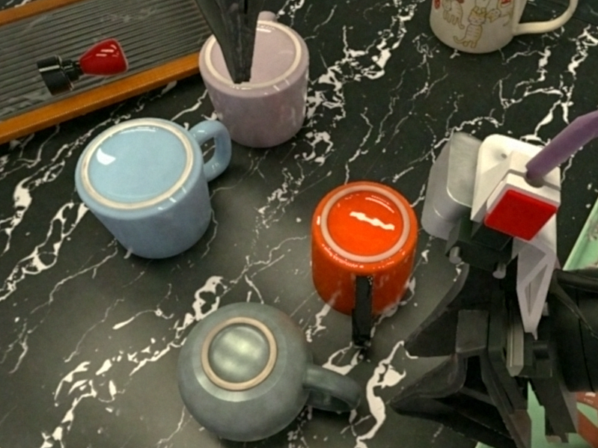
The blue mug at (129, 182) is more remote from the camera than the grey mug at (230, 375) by 0.091 m.
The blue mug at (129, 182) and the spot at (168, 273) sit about 0.094 m from each other.
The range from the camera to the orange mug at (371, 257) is 0.427 m.
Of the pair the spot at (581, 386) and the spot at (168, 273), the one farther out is the spot at (168, 273).
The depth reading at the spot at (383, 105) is 0.618 m.
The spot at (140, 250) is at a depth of 0.522 m.
